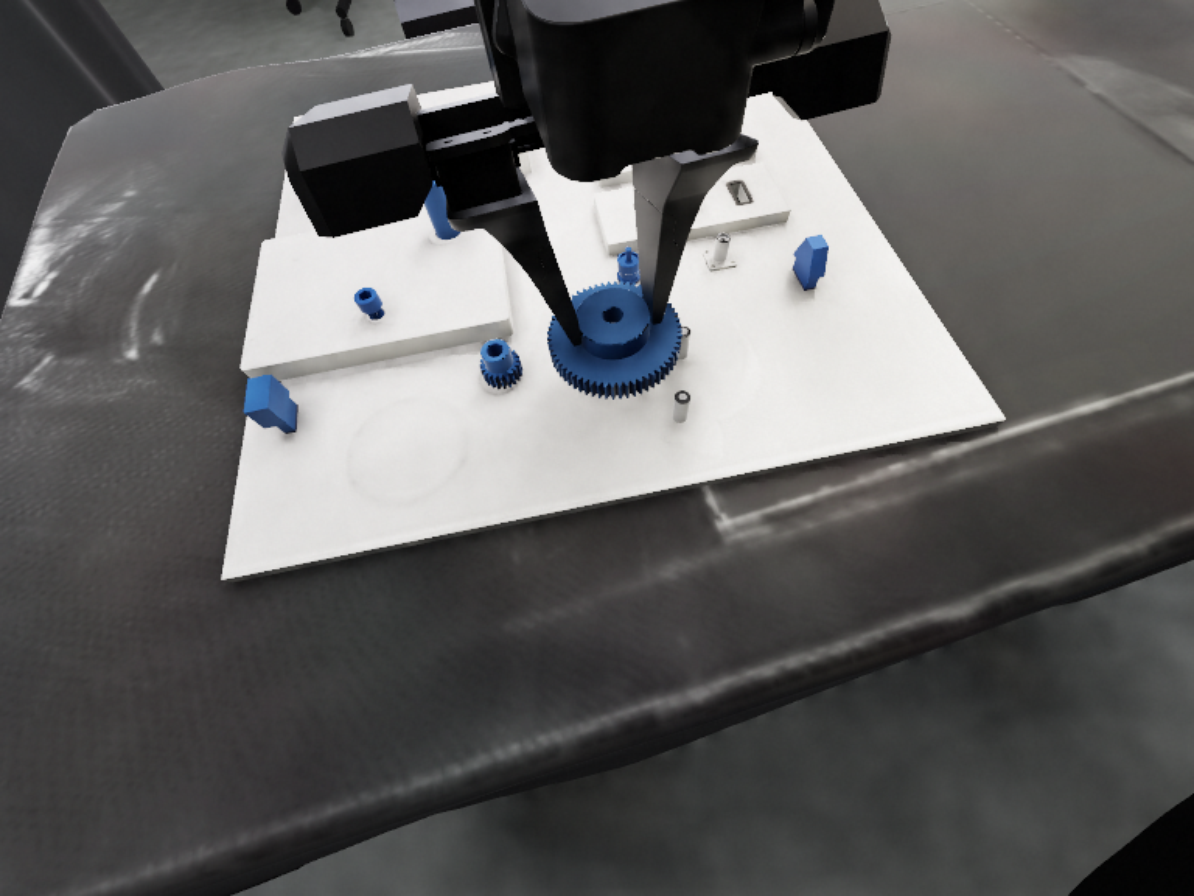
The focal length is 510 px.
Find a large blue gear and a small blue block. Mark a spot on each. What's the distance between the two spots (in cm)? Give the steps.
Large blue gear: pixel (633, 341), depth ≈ 21.9 cm
Small blue block: pixel (815, 248), depth ≈ 27.4 cm
Offset across the image ≈ 11.9 cm
Depth offset = 27.4 − 21.9 = 5.5 cm
Distance = √(offset across the image² + depth offset²) = √(11.9² + 5.5²) = 13.1 cm
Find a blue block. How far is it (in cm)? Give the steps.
Location: (283, 413)
Opposite edges: (245, 401), (298, 406)
Apparent size = √((298 − 245)² + (406 − 401)²) = 53 px
Physical size ≈ 2.8 cm
Depth = focal length × physical size / apparent size = 510 × 2.8 / 53 = 26.9 cm
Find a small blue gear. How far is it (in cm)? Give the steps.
Location: (498, 360)
Opposite edges: (491, 339), (507, 385)
Apparent size = √((507 − 491)² + (385 − 339)²) = 49 px
Physical size ≈ 2.6 cm
Depth = focal length × physical size / apparent size = 510 × 2.6 / 49 = 27.1 cm
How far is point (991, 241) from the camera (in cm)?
31.1
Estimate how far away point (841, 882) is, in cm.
74.6
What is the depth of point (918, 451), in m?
0.251
